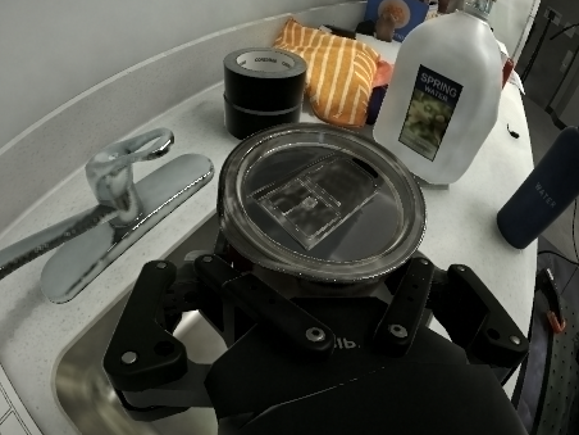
Is the spot at (250, 376) nearer to the point the photo was taken from than the dark blue bottle near (556, 191)?
=> yes
Which is closer to where the photo was taken from, the orange cloth near (346, 93) or the white plastic jug near (437, 112)?
=> white plastic jug
Work out whether the spot at (59, 347) or the spot at (454, 332) is the more distant one.
=> spot at (59, 347)
camera distance: the spot at (119, 199) less than the spot at (324, 281)?
=> no
For this image, determine the depth of the spot at (213, 415). Measure in cm. Leave out the unit.
=> 31.3
Please compute the straight-line distance between the white plastic jug near (437, 112) and the orange cloth near (346, 93). Measure in cm. Leave out the unit.
=> 17.7
